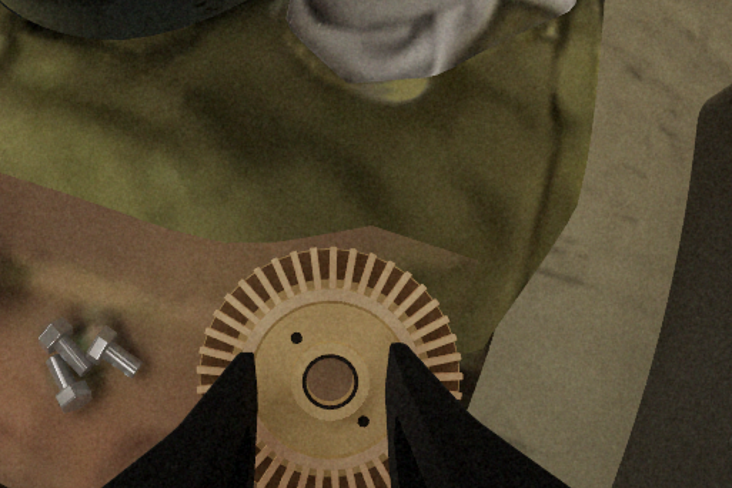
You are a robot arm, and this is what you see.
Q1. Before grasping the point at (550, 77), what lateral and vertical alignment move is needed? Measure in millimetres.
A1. Move 64 millimeters to the right and 46 millimeters up to align with the point at (550, 77).

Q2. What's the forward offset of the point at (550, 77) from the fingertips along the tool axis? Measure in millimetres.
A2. Approx. 62 millimeters.

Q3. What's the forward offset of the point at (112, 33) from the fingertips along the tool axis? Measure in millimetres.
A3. The point at (112, 33): 61 millimeters.

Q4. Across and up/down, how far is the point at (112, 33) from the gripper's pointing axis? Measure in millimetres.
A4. The sideways and vertical offset from the gripper's axis to the point at (112, 33) is 55 millimeters to the left and 59 millimeters up.

